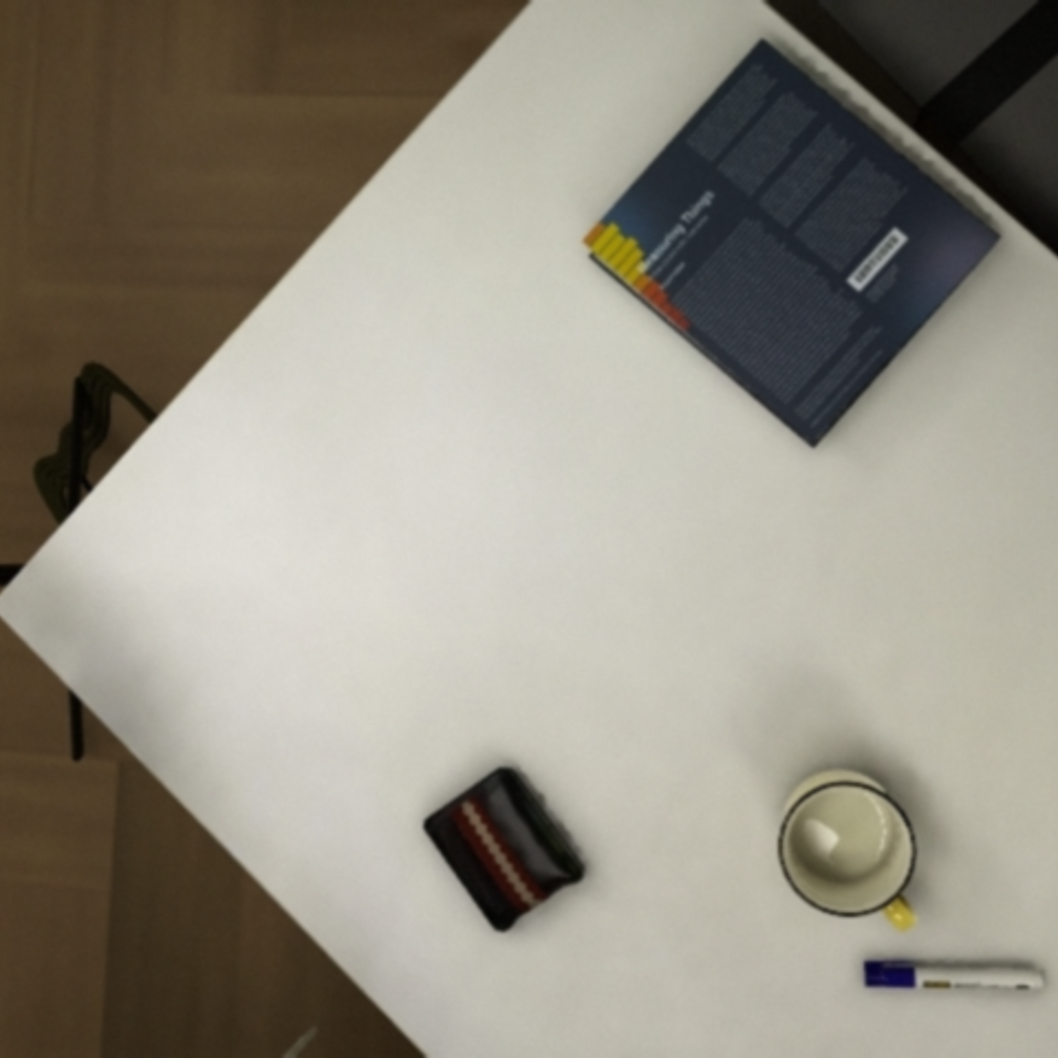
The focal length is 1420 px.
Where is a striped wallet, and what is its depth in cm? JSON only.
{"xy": [501, 840], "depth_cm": 111.4}
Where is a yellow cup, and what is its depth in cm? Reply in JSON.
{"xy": [840, 871], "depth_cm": 109.6}
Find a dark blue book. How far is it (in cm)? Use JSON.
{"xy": [783, 278], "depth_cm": 107.2}
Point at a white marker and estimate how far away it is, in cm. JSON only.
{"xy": [973, 975], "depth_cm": 107.3}
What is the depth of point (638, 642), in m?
1.13
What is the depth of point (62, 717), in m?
1.97
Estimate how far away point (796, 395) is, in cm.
106.8
